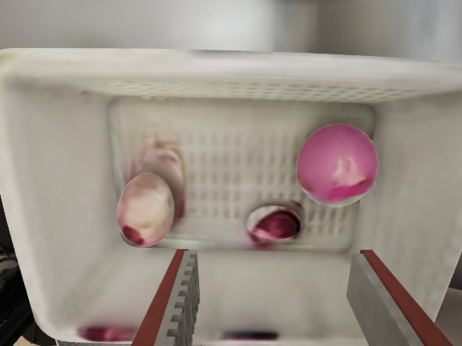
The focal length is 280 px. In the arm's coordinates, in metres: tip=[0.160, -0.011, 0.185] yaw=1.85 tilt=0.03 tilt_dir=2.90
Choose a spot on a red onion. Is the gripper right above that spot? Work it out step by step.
Red onion: pixel (325, 171)
Where the gripper would land: (255, 174)
Offset right in the picture ≈ 0.035 m
Offset up in the picture ≈ 0.015 m
Picture right, in the arm's axes = (cos(yaw), sin(yaw)) = (cos(1.85), sin(1.85)) = (-0.276, 0.961)
Picture up, in the arm's axes = (-sin(yaw), cos(yaw)) = (-0.961, -0.276)
Move = offset right × picture right + offset up × picture up = 0.035 × (-0.276, 0.961) + 0.015 × (-0.961, -0.276) = (-0.024, 0.029) m
Goal = tip + move = (0.160, -0.011) + (-0.024, 0.029) = (0.136, 0.018) m
Distance to move = √((-0.024)² + 0.029²) = 0.038 m
Lined up (within 0.02 m)? 0.038 ≥ 0.02, so no
